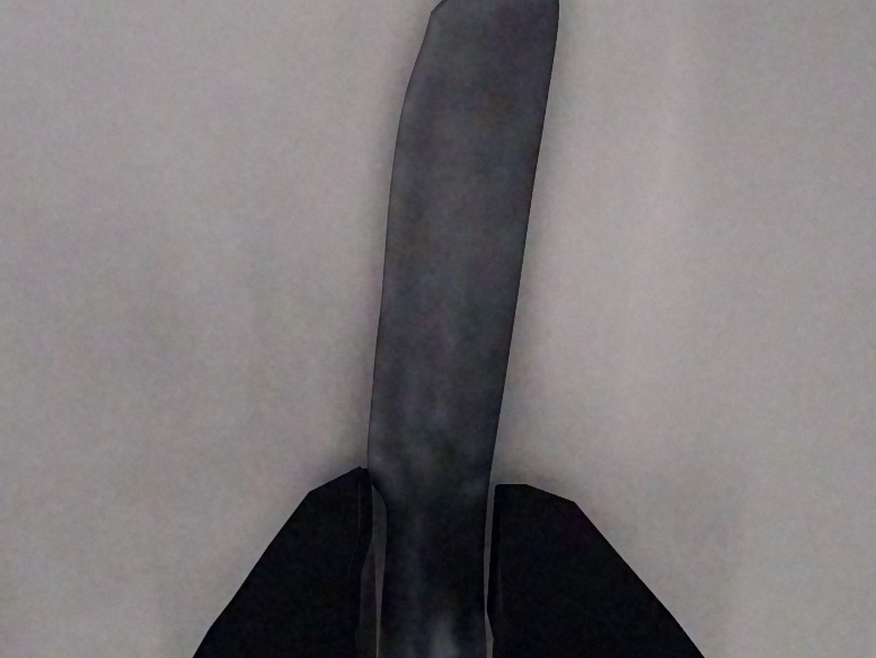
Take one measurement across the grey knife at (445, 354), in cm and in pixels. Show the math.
Real size ≈ 1.7 cm
Endpoints: (375, 348), (508, 361)
Size in pixels = √((508 - 375)² + (361 - 348)²) = 134 px
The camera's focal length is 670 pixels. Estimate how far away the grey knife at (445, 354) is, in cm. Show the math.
Depth = focal length · real size / size in pixels = 670 · 1.7 / 134 = 8.5 cm
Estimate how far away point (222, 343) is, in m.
0.102
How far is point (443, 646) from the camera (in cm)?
9.9
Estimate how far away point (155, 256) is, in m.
0.098
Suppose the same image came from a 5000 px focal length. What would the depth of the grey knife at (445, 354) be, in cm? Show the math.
Depth = focal length · real size / size in pixels = 5000 · 1.7 / 134 = 63.4 cm
